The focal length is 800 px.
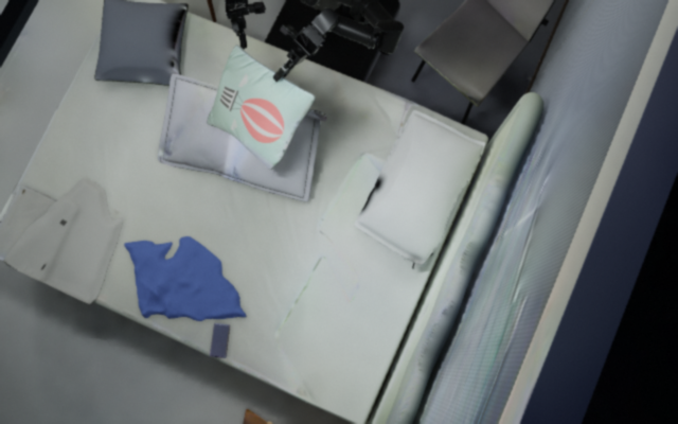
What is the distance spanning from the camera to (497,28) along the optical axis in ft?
13.416

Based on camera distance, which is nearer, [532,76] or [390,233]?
[390,233]

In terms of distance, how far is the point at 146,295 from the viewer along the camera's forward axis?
145.87 inches

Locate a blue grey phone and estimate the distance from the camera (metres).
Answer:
(218, 342), 3.688 metres

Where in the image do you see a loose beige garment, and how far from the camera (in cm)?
[84,246], 375.1 cm

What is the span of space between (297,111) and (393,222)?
69.1cm

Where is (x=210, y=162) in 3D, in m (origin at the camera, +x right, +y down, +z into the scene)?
(-0.607, -0.232, 3.783)

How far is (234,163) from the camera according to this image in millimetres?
3754

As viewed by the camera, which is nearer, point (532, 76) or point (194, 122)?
point (194, 122)

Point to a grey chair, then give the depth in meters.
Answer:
(507,30), 4.087 meters

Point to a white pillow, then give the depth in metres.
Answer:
(422, 165), 3.679 metres

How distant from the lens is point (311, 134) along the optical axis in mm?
3708

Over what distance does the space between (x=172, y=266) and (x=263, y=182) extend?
0.576m

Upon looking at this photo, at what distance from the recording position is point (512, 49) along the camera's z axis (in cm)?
406.9

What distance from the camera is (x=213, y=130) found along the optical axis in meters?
3.718

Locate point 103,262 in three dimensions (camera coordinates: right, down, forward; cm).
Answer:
(-110.0, 23.5, 374.6)

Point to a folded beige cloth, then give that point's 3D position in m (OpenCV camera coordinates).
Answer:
[20, 209], at (-1.498, -0.012, 3.775)

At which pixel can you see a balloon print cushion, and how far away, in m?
(254, 94), 3.404 m

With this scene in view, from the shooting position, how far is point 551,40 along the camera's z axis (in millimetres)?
4524

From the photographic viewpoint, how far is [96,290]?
372.8 centimetres

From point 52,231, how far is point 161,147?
25.11 inches

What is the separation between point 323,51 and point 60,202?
1547 mm

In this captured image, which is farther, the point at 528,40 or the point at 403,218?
the point at 528,40
